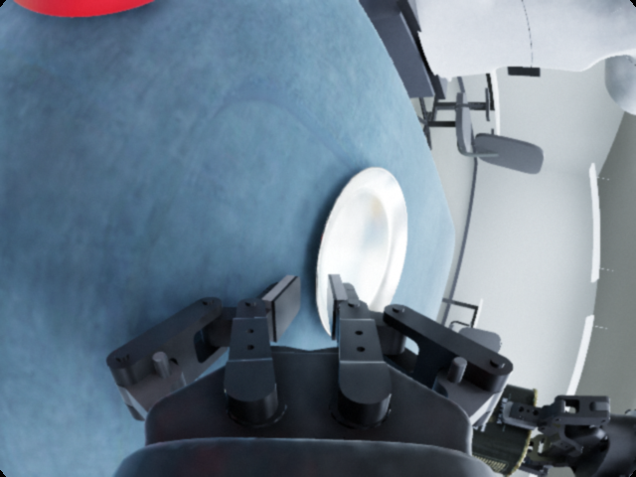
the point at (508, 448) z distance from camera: 14.1cm
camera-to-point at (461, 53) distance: 24.9cm
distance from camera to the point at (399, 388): 6.3cm
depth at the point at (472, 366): 6.8cm
